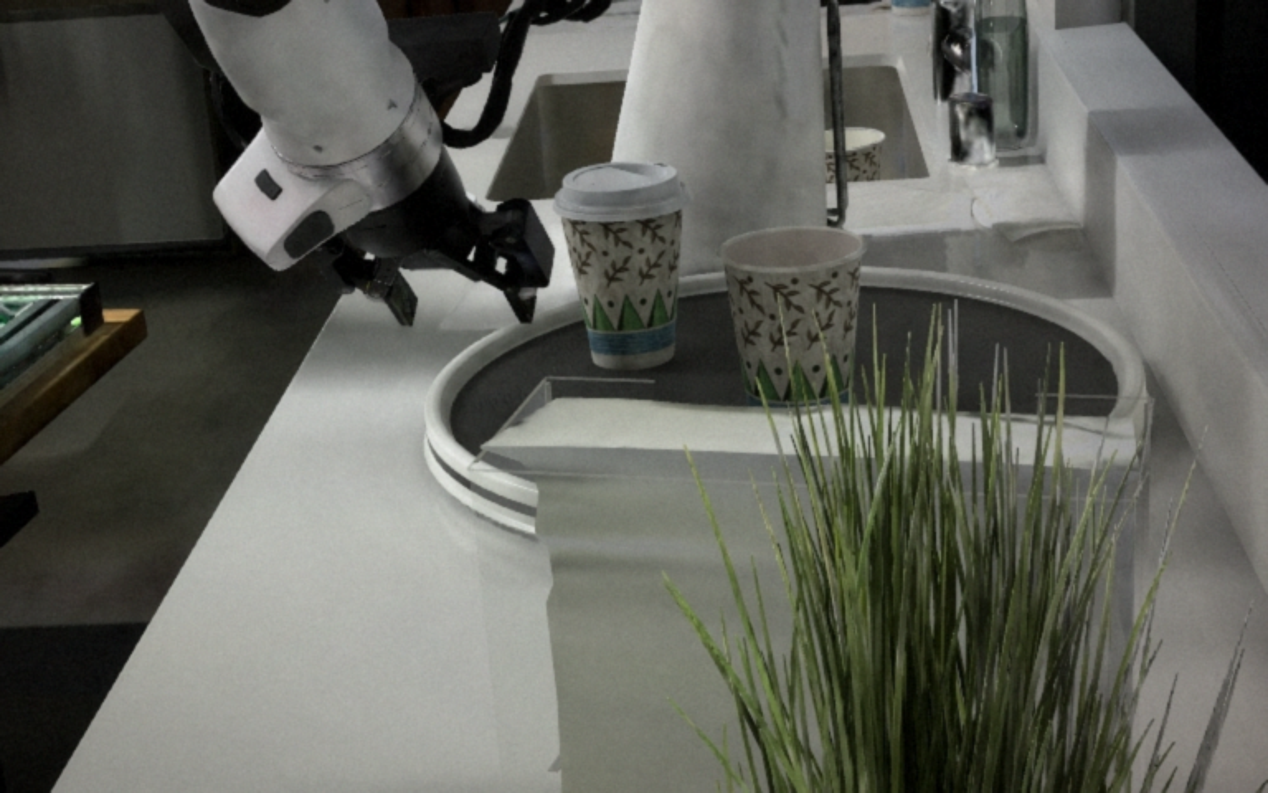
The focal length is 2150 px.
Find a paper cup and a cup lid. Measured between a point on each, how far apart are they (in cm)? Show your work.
Paper cup: pixel (613, 276), depth ≈ 139.2 cm
Cup lid: pixel (636, 184), depth ≈ 138.7 cm
Offset in the image plane ≈ 6.1 cm
Depth offset = 139.2 − 138.7 = 0.5 cm
Distance = √(offset in the image plane² + depth offset²) = √(6.1² + 0.5²) = 6.1 cm
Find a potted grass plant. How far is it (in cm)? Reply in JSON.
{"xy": [1003, 744], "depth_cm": 54.6}
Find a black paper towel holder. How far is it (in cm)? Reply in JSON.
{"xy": [841, 134], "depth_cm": 159.6}
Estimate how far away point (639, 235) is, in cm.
138.1
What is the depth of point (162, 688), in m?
1.085
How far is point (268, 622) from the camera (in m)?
1.148
